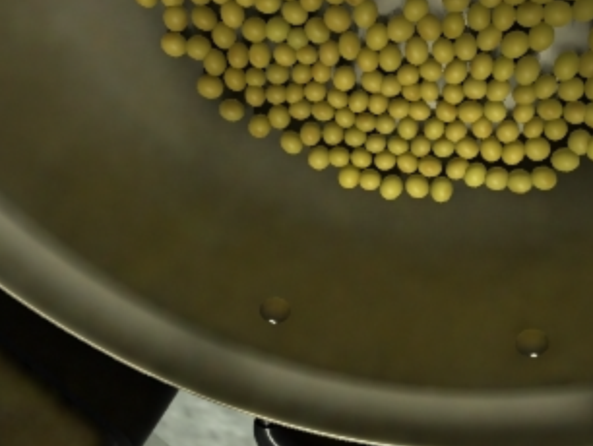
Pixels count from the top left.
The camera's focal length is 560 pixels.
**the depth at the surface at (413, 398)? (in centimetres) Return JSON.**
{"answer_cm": 13.8}

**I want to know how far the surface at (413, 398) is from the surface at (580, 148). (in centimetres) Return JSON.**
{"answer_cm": 8.3}

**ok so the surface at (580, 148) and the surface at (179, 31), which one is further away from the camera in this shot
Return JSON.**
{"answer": "surface at (179, 31)"}

